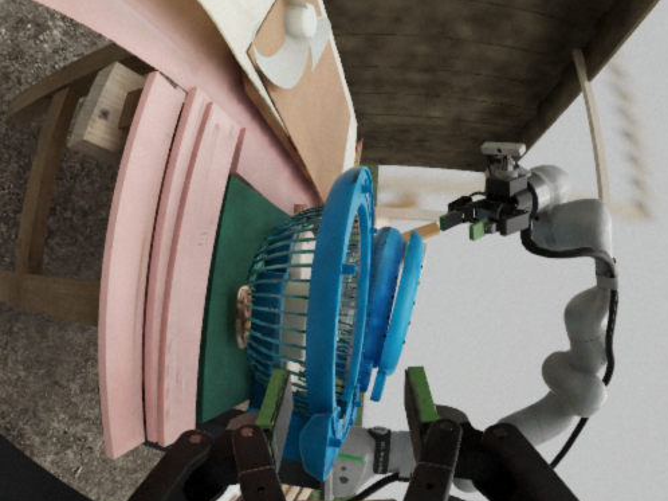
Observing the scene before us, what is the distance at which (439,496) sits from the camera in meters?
0.068

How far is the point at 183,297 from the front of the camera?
230 millimetres

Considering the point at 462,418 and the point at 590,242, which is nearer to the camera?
the point at 462,418

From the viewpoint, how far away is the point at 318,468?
205 millimetres

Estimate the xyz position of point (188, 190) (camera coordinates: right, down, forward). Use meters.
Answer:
(-0.110, -0.047, 0.235)

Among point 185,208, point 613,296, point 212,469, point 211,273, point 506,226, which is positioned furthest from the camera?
point 613,296

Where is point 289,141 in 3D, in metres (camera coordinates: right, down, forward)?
(-0.054, -0.130, 0.384)

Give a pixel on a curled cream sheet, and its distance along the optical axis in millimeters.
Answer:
(246, 3), 224 millimeters

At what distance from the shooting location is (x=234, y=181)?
0.943 ft

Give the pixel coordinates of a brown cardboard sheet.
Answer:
[318, 149]

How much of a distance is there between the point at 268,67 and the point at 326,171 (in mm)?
264

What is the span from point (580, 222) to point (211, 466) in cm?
63.6

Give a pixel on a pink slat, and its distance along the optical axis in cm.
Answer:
(213,132), 25.7 cm

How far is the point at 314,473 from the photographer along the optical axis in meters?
0.206

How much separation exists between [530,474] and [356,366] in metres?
0.366

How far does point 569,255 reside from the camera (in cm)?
45.0

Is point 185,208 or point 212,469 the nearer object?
point 212,469

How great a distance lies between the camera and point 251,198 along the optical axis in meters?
0.325

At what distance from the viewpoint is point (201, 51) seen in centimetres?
24.5

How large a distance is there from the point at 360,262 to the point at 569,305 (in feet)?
1.706
